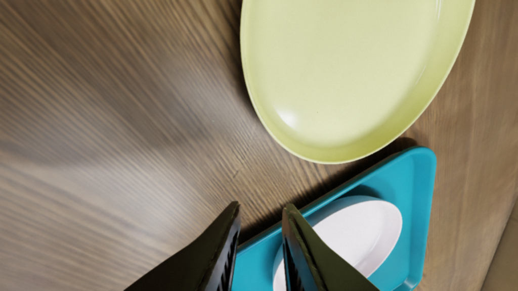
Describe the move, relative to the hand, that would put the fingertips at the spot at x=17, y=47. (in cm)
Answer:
Left by 12.2 cm / up by 7.6 cm / forward by 3.0 cm
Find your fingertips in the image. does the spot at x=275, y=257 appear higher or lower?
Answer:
Lower
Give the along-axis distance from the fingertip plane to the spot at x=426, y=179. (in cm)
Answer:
About 13.3 cm
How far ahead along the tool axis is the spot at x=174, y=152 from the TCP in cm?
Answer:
About 5.1 cm
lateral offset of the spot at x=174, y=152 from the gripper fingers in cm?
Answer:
Left by 6.6 cm
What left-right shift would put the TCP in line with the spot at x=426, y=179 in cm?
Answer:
Right by 20.6 cm
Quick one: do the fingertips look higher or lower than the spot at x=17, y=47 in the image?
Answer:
Lower
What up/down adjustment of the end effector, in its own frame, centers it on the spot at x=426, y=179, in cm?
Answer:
Down by 6.7 cm
